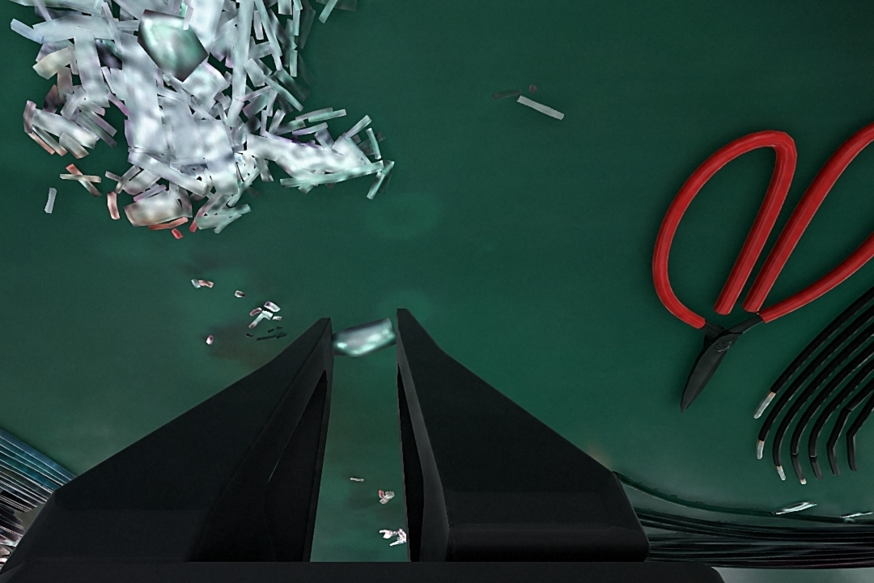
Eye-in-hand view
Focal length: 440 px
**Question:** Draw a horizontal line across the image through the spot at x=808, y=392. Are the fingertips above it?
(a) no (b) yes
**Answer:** b

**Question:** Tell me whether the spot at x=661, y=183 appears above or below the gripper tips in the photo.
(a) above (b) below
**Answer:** a

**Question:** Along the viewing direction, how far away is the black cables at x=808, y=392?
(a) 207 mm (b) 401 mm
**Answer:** a

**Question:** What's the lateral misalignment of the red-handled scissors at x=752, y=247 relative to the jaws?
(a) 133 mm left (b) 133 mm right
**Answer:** b

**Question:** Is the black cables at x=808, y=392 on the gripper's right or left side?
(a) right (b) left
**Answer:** a

